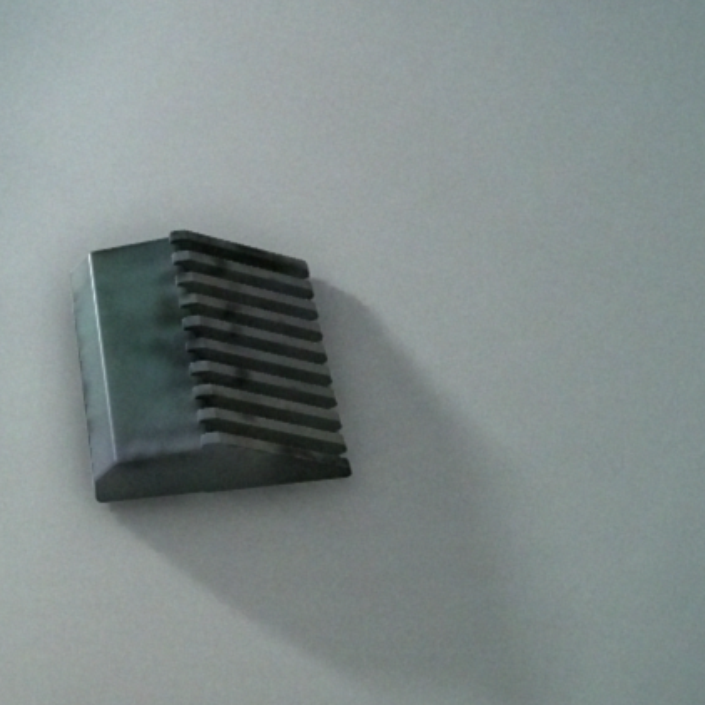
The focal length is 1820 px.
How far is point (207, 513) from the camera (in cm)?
30.8
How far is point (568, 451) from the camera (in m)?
0.313
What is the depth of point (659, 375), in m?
0.322
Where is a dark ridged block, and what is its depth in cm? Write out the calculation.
Location: (197, 341)
Edges: (80, 374), (323, 346)
Apparent size = √((323 − 80)² + (374 − 346)²) = 245 px
Physical size ≈ 4.4 cm
Depth = focal length × physical size ÷ apparent size = 1820 × 4.4 ÷ 245 = 32.7 cm
